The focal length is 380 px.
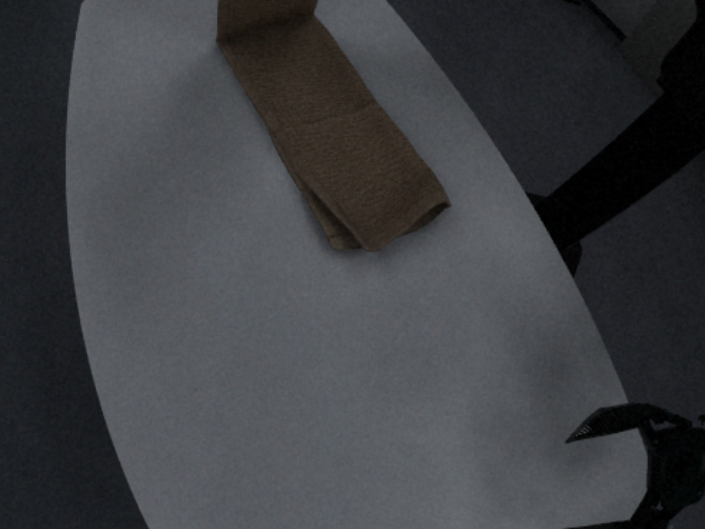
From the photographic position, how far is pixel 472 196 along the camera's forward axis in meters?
0.50

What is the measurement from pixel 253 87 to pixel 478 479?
1.811ft

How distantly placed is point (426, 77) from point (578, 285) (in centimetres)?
138.4

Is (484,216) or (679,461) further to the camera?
(484,216)

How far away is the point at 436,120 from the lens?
541mm

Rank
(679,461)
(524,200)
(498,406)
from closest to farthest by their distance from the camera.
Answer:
(679,461) → (498,406) → (524,200)

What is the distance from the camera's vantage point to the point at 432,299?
427 millimetres

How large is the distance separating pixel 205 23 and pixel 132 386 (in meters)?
0.54

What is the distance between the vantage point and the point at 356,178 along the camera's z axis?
44.8 centimetres

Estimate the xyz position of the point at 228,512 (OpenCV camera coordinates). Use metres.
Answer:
(-0.113, 0.232, 0.290)

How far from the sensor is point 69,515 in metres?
0.75

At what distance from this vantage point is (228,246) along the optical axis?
384 mm

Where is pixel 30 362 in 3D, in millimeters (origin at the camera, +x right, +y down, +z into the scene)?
(-995, 340, 872)

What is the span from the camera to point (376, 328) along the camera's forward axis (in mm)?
397

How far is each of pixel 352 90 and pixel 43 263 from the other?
1169mm

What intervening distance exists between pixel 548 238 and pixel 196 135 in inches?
19.95

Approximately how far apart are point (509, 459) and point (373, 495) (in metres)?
0.16

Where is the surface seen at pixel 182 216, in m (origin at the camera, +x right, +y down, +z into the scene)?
(-0.183, -0.048, 0.381)

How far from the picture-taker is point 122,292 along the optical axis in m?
0.34

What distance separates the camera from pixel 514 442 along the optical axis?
38.6 cm

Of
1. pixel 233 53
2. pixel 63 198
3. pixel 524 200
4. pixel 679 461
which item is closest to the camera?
pixel 679 461

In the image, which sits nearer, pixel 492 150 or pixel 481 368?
pixel 481 368

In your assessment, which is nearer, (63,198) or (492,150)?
(492,150)
